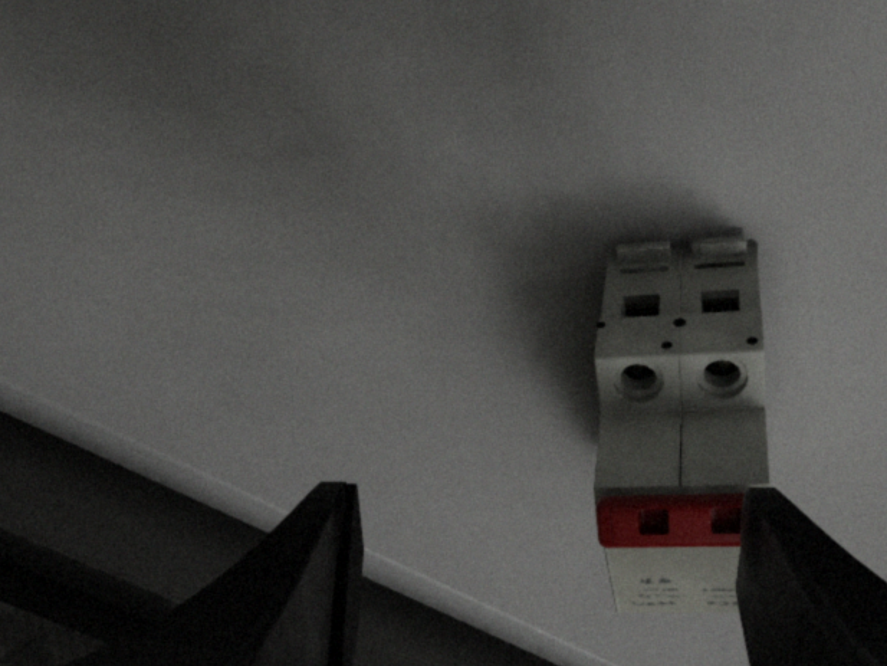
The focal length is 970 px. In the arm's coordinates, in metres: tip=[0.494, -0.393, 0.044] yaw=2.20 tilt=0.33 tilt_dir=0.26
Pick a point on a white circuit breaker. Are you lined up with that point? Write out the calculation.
White circuit breaker: pixel (670, 383)
Spot straight below the gripper: (591, 227)
Offset right in the picture ≈ 0.019 m
Offset up in the picture ≈ -0.008 m
Picture right, in the arm's axes = (cos(yaw), sin(yaw)) = (cos(2.20), sin(2.20)) = (-0.589, 0.808)
Picture up, in the arm's axes = (-sin(yaw), cos(yaw)) = (-0.808, -0.589)
Move = offset right × picture right + offset up × picture up = 0.019 × (-0.589, 0.808) + (-0.008) × (-0.808, -0.589) = (-0.005, 0.020) m
New position = tip + move = (0.494, -0.393) + (-0.005, 0.020) = (0.489, -0.373) m
Length of the move = √((-0.005)² + 0.020²) = 0.021 m
Lined up (within 0.02 m)? 0.021 ≥ 0.02, so no
